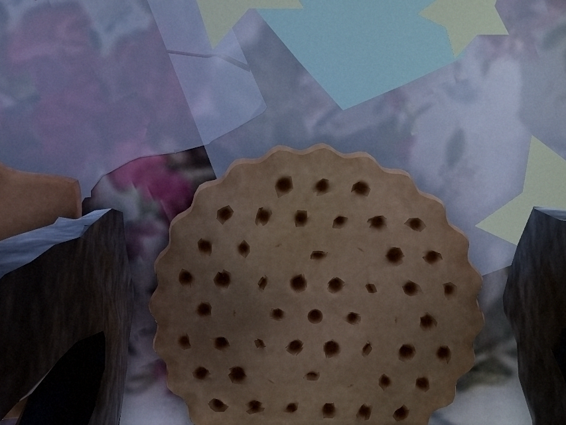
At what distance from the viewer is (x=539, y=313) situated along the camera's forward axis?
0.07 meters

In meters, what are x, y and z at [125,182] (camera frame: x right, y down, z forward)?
(-0.023, -0.004, 0.086)

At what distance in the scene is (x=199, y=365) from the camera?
0.08 meters

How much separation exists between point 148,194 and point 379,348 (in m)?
0.04

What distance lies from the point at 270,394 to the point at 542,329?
3.7 cm

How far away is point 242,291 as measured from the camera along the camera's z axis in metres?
0.08

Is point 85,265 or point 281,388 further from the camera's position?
point 281,388

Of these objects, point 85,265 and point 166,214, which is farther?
point 166,214

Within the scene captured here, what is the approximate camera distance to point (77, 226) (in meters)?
0.06

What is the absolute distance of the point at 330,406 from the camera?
0.08 metres

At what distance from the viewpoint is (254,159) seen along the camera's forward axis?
0.08m

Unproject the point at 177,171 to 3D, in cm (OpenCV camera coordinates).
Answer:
(-1.6, -0.6, 8.6)

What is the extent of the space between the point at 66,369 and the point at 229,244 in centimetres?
2.6

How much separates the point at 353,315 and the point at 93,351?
0.116 ft

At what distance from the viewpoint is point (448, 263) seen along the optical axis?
81mm

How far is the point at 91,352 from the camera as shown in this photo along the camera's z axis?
66 mm
